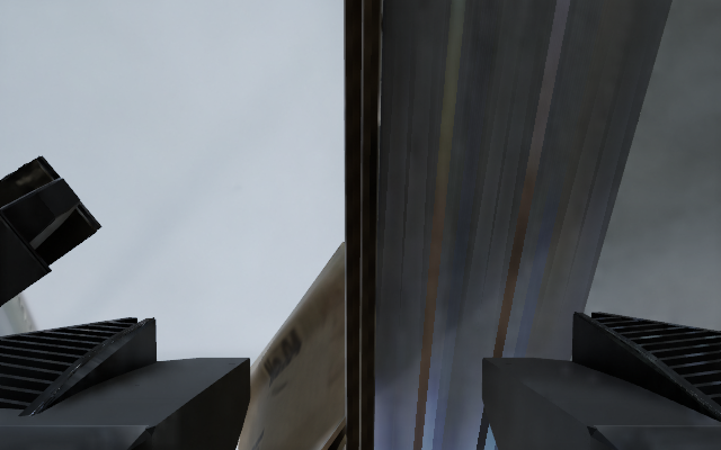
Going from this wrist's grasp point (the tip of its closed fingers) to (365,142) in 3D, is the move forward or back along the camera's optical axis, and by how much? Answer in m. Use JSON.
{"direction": "back", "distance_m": 0.028}

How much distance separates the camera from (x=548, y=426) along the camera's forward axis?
0.092 metres

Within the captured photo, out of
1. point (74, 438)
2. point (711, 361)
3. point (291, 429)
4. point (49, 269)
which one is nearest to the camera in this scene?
point (74, 438)

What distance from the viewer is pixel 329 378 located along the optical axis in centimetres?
54.3

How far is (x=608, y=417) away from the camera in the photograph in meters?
0.081

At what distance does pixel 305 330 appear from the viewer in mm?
612

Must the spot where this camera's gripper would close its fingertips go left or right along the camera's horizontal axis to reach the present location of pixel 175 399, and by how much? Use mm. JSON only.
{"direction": "left", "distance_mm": 22}

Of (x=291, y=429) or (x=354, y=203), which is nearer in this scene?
(x=354, y=203)

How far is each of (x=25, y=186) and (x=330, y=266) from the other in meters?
0.418

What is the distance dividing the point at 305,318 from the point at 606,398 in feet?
1.734

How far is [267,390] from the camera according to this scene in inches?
24.54

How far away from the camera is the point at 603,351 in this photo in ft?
0.386

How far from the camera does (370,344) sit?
131 mm

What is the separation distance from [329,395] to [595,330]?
1.390 ft

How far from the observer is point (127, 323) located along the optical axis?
0.415 feet

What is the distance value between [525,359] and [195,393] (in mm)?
62

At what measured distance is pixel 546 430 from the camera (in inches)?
3.65

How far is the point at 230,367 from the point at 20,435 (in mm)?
56

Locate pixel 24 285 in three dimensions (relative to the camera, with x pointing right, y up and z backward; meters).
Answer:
(-0.074, -0.013, -0.180)

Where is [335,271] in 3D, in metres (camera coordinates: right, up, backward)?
(-0.019, -0.035, -0.608)

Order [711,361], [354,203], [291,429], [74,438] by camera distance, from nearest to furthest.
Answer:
1. [74,438]
2. [711,361]
3. [354,203]
4. [291,429]

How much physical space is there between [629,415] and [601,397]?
1.2 cm

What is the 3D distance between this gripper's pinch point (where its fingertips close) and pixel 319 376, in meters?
0.421

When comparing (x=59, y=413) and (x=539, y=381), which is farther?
(x=539, y=381)

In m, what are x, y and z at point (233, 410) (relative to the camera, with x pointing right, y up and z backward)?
(-0.019, -0.028, -0.124)

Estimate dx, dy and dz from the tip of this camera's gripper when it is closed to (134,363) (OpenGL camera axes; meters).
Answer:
(-0.034, 0.006, 0.023)

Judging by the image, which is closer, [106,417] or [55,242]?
[106,417]
